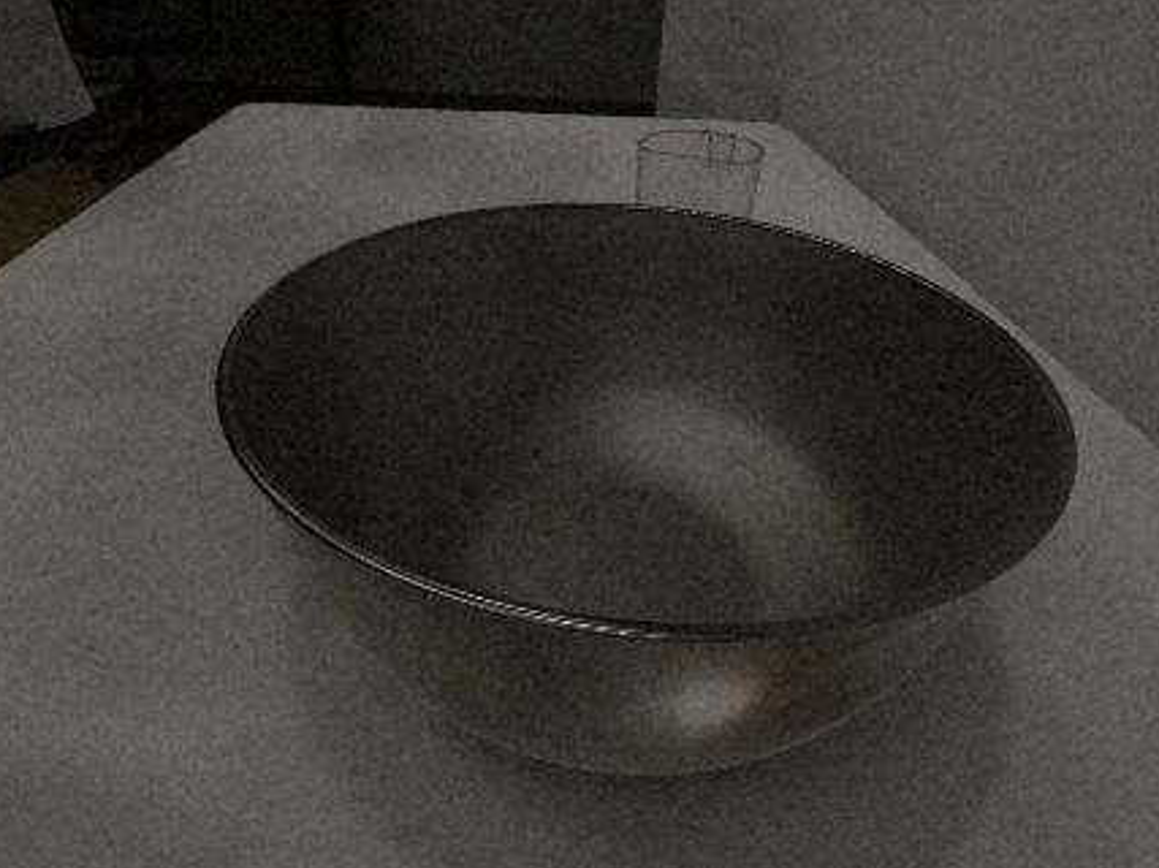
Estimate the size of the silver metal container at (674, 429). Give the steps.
True span: about 17.2 cm
Edges: (261, 489), (1071, 489)
Span in the image = 1071 - 261 = 810 px
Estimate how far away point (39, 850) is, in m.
0.18
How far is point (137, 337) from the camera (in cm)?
39.5
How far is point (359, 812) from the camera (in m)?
0.20
